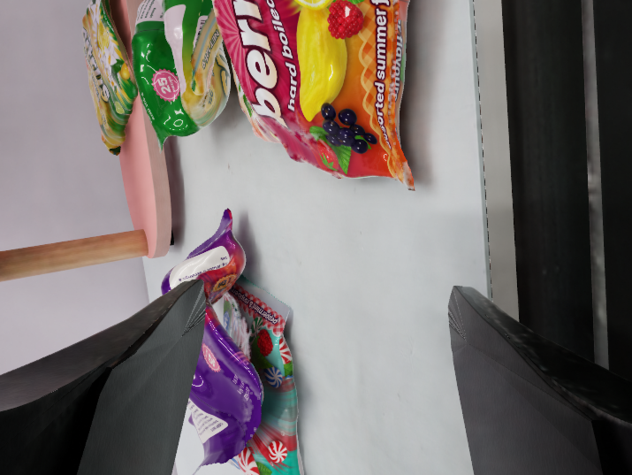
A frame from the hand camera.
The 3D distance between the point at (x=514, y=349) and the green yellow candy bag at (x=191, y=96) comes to 22.8 cm.
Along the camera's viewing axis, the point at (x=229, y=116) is 37.6 cm out.
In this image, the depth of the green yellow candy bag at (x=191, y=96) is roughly 28.2 cm.
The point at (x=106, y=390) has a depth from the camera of 8.8 cm.
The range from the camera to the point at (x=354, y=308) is 26.6 cm.
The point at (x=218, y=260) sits 36.9 cm from the camera.
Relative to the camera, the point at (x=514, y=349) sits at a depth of 10.0 cm.
